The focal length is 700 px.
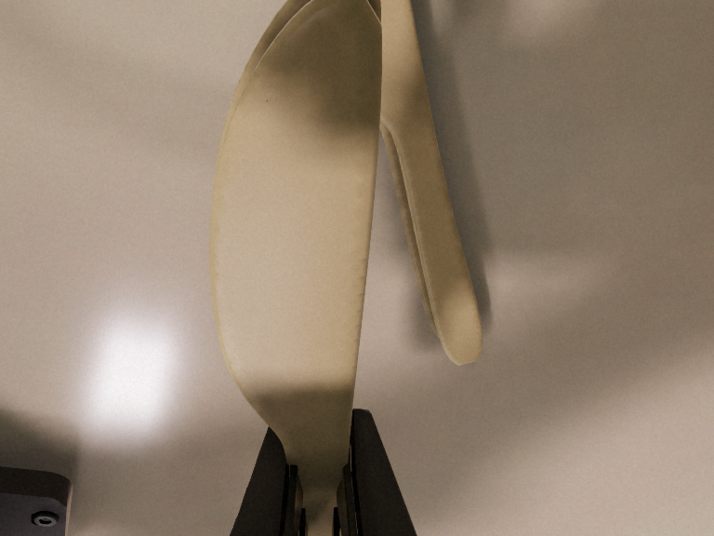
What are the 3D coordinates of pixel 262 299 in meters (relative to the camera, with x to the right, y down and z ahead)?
(-0.011, 0.003, 0.077)

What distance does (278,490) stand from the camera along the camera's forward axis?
0.327 feet

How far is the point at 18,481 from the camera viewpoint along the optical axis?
0.808ft

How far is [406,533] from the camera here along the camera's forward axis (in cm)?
9.4

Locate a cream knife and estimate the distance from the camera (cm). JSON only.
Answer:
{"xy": [333, 75], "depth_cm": 5.6}

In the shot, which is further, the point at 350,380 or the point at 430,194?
the point at 430,194

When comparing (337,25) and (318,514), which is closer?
(337,25)

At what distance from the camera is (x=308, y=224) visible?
6.8 cm

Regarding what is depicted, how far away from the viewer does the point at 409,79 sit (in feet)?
0.51

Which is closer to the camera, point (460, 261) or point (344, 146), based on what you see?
point (344, 146)

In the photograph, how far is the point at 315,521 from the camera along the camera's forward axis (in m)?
0.12

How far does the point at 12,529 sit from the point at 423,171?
0.701 ft

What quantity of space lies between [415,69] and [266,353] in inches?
3.57

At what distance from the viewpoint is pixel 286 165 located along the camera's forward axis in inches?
2.48

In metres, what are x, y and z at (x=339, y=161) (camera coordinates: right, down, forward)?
(-0.002, -0.010, 0.063)

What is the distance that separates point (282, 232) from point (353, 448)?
0.172 ft

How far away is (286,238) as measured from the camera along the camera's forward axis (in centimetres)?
7.0
